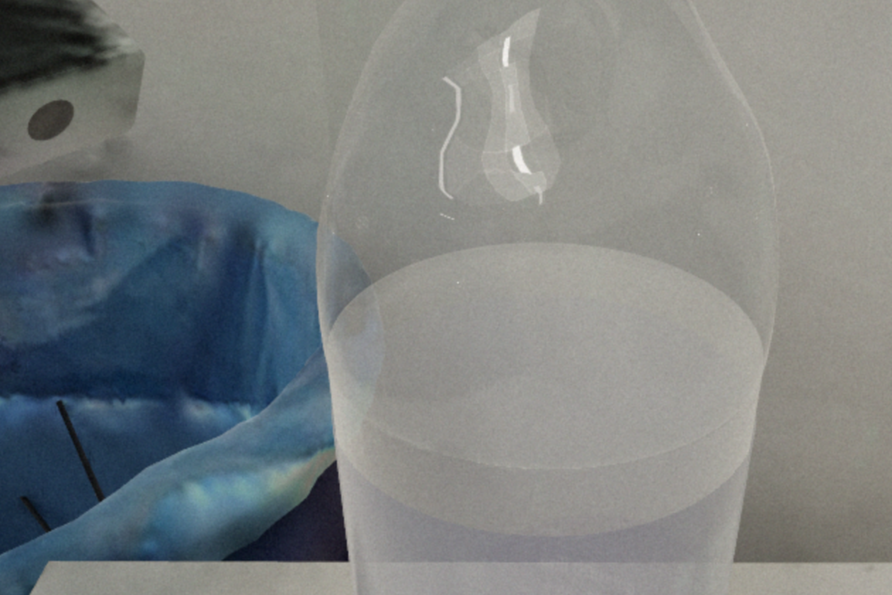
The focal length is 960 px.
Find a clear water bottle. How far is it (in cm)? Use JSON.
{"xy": [569, 483], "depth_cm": 13.1}
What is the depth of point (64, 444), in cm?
92.0
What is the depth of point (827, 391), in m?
0.63
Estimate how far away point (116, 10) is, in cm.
86.1
